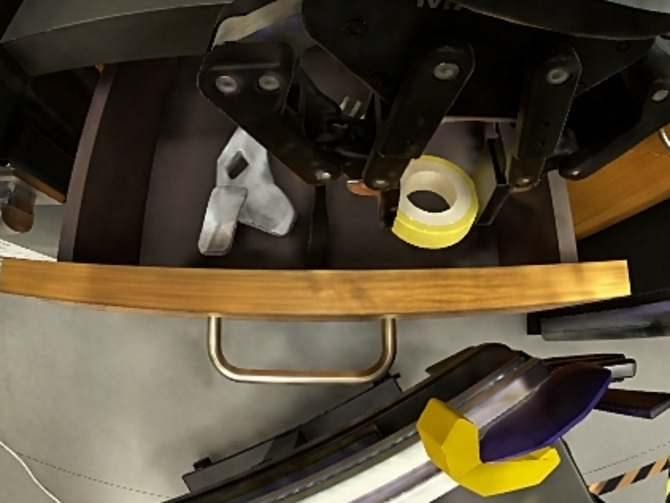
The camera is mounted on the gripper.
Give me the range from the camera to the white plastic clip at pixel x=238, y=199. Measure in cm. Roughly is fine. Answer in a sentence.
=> The white plastic clip at pixel x=238, y=199 sits 25 cm from the camera.
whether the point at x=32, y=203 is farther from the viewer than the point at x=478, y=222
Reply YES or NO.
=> YES
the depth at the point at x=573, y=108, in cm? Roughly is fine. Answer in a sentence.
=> The camera is separated from the point at x=573, y=108 by 11 cm.
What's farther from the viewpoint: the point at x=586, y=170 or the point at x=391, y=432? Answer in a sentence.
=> Between the point at x=391, y=432 and the point at x=586, y=170, the one that lies farther from the camera is the point at x=391, y=432.
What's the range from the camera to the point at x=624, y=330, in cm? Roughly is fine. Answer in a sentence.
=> In camera coordinates, the point at x=624, y=330 has a depth of 55 cm.
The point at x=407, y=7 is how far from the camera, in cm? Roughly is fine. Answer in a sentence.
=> From where the picture was taken, the point at x=407, y=7 is about 6 cm away.
